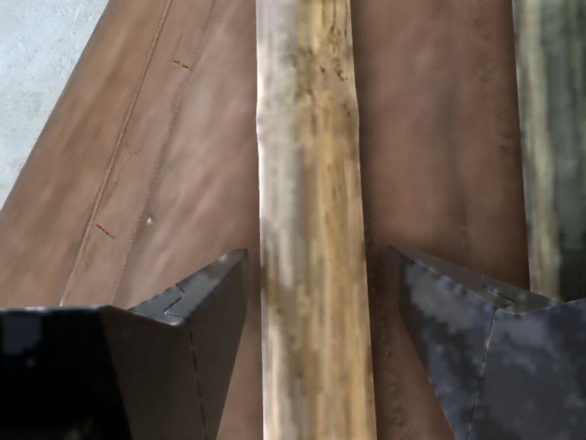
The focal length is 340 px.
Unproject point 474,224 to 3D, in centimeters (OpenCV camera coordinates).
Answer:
(6.0, 0.1, 11.3)

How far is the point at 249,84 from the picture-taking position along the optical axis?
14.8 centimetres

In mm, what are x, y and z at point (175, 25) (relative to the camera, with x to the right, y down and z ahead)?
(-57, -94, 166)

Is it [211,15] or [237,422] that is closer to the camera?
[237,422]

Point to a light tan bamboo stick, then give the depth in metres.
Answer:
(295,81), 0.102 metres

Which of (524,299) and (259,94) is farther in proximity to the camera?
(259,94)

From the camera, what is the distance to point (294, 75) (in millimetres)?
103

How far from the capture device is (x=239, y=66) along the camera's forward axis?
0.495 ft

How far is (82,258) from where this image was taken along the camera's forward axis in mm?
166

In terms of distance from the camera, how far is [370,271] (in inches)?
4.79

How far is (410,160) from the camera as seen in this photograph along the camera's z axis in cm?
12.2

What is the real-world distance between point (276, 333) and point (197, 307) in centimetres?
3.8

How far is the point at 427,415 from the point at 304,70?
0.378ft

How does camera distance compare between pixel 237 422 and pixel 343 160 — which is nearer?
pixel 343 160

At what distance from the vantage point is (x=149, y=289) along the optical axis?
0.151 m

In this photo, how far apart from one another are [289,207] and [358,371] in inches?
1.95

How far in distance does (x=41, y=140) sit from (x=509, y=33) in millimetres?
223

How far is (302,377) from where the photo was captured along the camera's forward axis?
0.299ft
